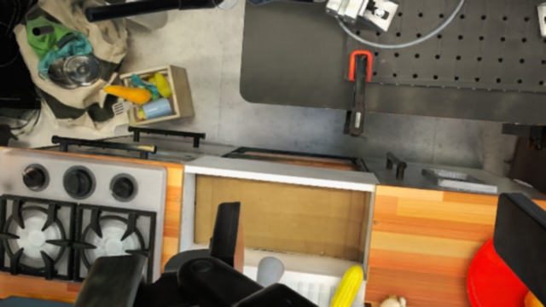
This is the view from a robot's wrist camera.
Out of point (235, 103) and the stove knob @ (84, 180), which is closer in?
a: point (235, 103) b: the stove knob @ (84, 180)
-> b
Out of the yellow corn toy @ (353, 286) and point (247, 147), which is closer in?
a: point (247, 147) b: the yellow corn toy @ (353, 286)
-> b
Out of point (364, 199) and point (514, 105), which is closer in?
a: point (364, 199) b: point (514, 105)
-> b
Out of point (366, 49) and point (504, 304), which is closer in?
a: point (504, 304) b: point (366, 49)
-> b
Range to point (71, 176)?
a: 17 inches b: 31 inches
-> b
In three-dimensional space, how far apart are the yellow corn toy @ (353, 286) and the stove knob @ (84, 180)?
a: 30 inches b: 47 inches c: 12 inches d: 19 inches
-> d
